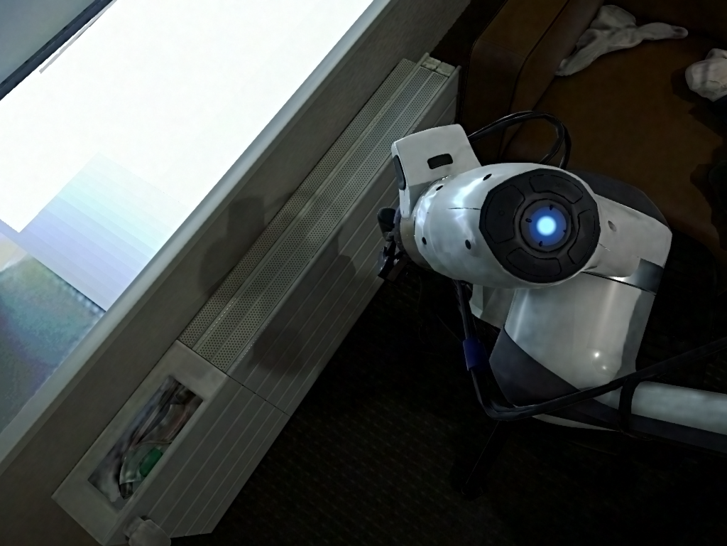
Prompt: Could you estimate how far the white cloth located at (623, 33) is from the camera? Round it.
Response: 128 centimetres

Prompt: Which is the closer of the two, point (211, 543) or point (634, 274)?
Response: point (634, 274)

Prompt: distance camera point (360, 181)
Round it.
Response: 101 centimetres

Prompt: Straight-line distance, the white cloth located at (623, 33) to point (211, 543)? Round it.
Response: 161 centimetres

Prompt: Hey, which is nearer the camera, point (657, 131) or point (650, 358)?
Response: point (657, 131)

Prompt: How far off is point (509, 92) from whoever took this picture? Round it.
Response: 106 centimetres

